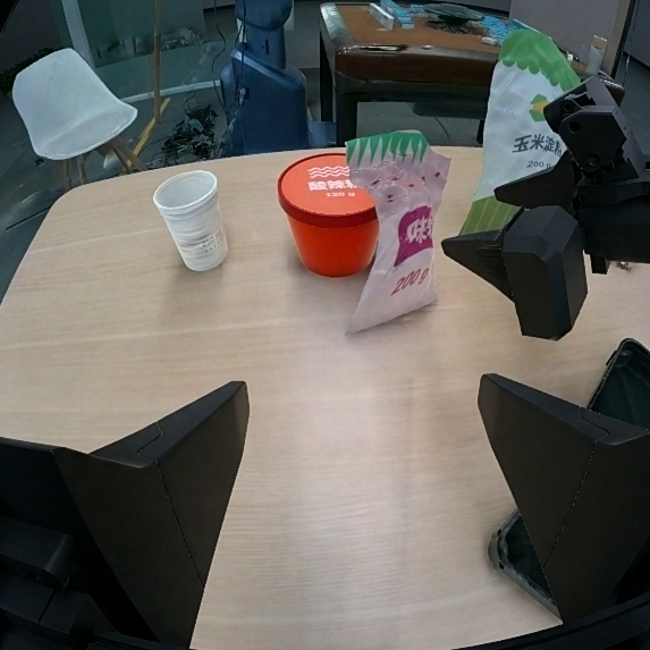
fingertip approach distance the white cup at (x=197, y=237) (inches):
12.7
the round tub at (x=335, y=251) axial distance ahead of gripper (inches):
12.0
the white cup left-right offset from the gripper axis (inches; use signs: + is right):
-6.2
forward reach from the fingertips to point (x=390, y=576) (inches):
3.5
